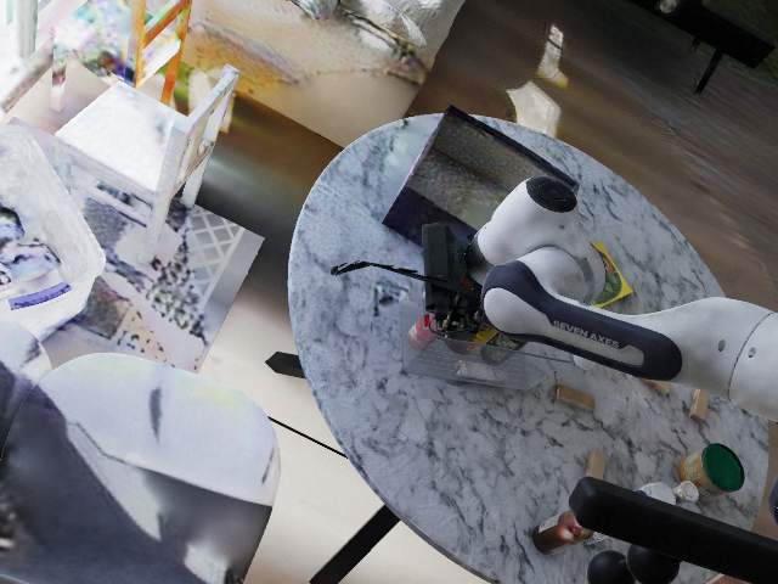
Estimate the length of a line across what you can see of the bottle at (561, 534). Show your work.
Actual size ≈ 4.8 cm
Opposite edges: (553, 517), (568, 547)
Apparent size = √((568 - 553)² + (547 - 517)²) = 34 px
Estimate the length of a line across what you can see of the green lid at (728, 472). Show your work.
Actual size ≈ 9.0 cm
Opposite edges: (705, 449), (742, 486)
Apparent size = √((742 - 705)² + (486 - 449)²) = 52 px
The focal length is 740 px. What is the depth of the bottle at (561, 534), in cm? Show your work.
Distance from the camera = focal length · actual size / apparent size = 740 · 4.8 / 34 = 104.5 cm
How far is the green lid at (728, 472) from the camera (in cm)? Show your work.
Distance from the camera = focal length · actual size / apparent size = 740 · 9.0 / 52 = 128.1 cm
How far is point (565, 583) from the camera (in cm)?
115.4
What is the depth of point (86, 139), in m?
1.775
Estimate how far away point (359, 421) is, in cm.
115.5
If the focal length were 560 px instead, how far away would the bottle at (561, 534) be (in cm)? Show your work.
Distance from the camera = focal length · actual size / apparent size = 560 · 4.8 / 34 = 79.1 cm
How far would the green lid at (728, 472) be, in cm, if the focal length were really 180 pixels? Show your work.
Distance from the camera = focal length · actual size / apparent size = 180 · 9.0 / 52 = 31.2 cm
